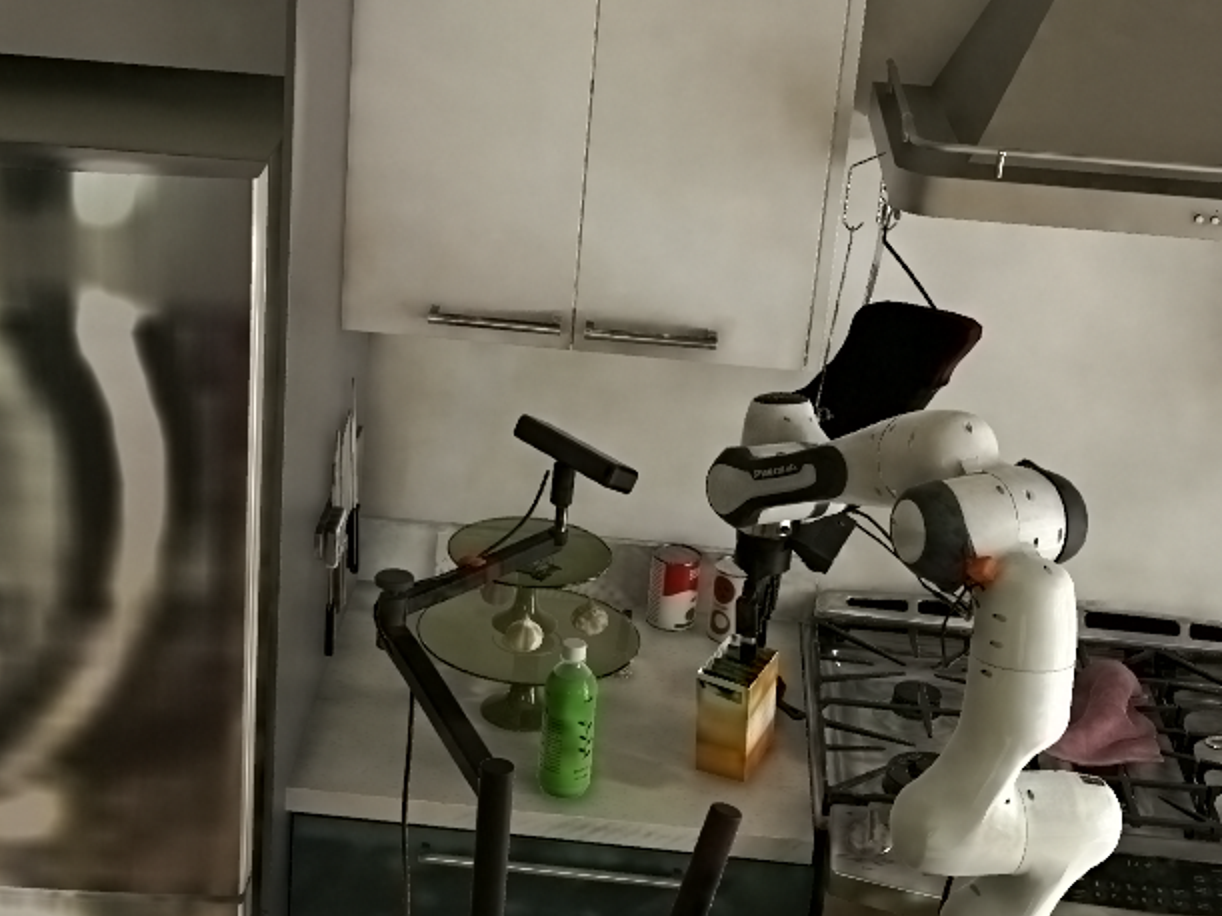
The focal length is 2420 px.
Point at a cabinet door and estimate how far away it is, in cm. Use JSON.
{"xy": [489, 111], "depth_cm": 301.9}
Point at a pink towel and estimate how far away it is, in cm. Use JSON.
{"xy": [1091, 723], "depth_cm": 318.3}
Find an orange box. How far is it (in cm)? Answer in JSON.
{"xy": [733, 733], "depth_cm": 310.8}
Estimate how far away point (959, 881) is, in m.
2.94
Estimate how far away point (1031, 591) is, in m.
2.51
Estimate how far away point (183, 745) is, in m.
2.79
